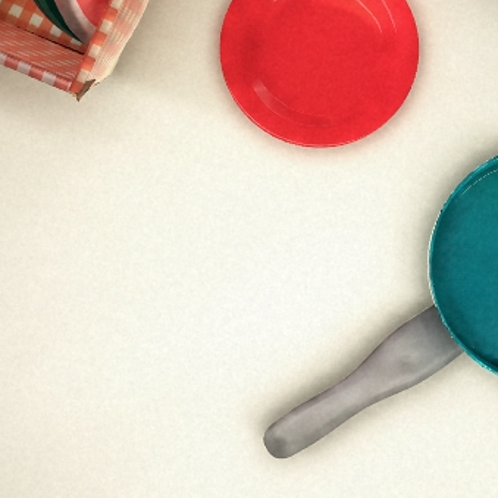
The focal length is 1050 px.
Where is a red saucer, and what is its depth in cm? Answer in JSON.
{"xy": [335, 53], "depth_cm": 51.3}
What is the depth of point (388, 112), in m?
0.51
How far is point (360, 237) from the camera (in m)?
0.51
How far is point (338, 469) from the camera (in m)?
0.51
